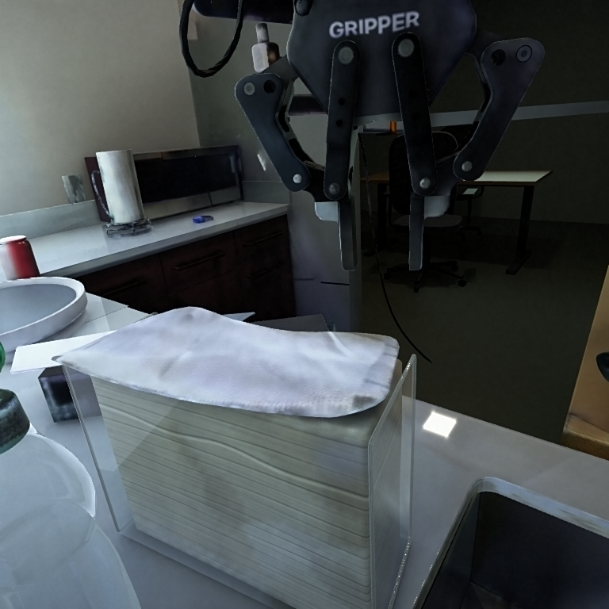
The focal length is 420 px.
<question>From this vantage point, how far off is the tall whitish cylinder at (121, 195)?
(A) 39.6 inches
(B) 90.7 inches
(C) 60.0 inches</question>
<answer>(C)</answer>
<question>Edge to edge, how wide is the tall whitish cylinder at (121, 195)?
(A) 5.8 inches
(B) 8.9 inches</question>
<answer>(A)</answer>
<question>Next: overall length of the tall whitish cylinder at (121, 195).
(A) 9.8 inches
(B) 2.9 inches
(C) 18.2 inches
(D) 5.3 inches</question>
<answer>(A)</answer>
